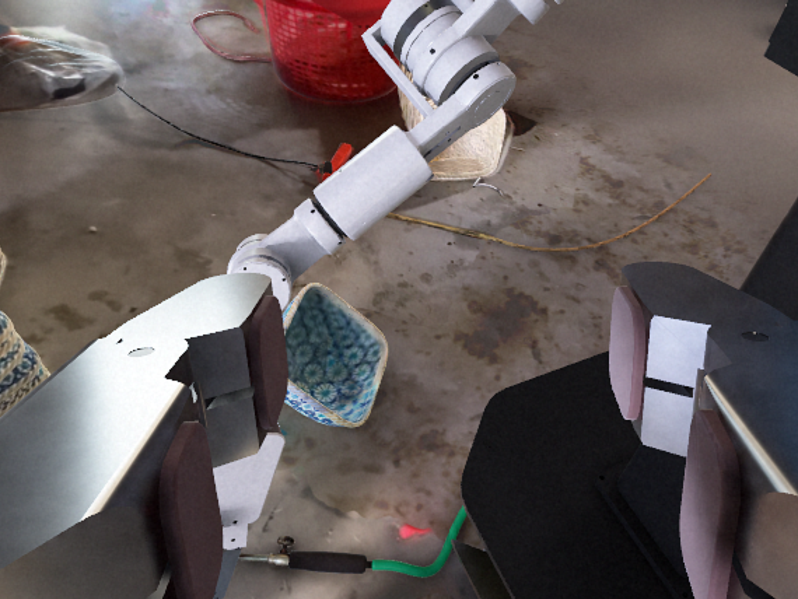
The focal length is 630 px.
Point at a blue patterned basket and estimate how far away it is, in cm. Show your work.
Position in the image: (356, 358)
Edges: (335, 293), (335, 426)
Span in pixels = 426 - 293 = 133 px
True span ≈ 24.0 cm
Depth = focal length · true span / span in pixels = 630 · 24.0 / 133 = 113.7 cm
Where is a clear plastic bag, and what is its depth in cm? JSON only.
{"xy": [42, 90], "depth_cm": 172.4}
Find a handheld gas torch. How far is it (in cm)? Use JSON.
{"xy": [342, 566], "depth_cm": 94.0}
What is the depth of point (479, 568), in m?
0.852
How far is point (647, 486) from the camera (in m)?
0.749
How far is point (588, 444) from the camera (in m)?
0.865
